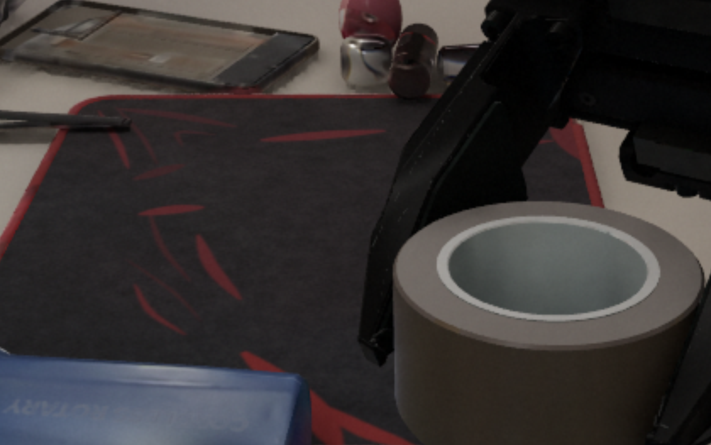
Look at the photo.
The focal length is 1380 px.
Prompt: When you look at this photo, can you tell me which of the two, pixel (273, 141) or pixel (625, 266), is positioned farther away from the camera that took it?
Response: pixel (273, 141)

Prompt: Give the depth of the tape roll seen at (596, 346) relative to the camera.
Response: 19.8 cm

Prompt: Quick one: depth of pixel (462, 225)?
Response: 23.3 cm

